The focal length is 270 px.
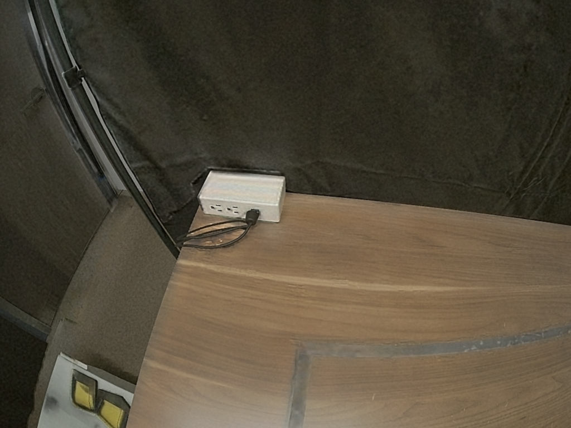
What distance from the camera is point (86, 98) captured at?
1.129 feet

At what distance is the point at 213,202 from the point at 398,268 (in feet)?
1.050

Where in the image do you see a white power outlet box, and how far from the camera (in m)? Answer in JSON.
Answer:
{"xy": [265, 200], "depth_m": 0.434}

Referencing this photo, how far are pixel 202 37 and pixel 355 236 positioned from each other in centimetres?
37.4

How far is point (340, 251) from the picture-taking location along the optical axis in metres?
0.427

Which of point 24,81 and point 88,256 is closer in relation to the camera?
point 24,81

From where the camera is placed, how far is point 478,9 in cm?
20.9

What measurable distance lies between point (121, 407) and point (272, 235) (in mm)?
825

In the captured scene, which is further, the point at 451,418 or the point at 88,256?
the point at 88,256

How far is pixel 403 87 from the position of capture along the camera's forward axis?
312 mm

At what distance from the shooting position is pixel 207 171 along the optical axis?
1.665 ft

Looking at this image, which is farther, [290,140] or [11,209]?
[11,209]

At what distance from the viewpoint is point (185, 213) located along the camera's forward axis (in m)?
0.595

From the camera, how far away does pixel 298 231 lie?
453 millimetres

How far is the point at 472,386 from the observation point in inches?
10.72

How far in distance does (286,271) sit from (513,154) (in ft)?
1.415

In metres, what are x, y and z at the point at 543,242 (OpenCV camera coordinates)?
(0.569, 0.063, 0.412)

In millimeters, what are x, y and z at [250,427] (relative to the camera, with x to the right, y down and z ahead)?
(-43, 264, 266)
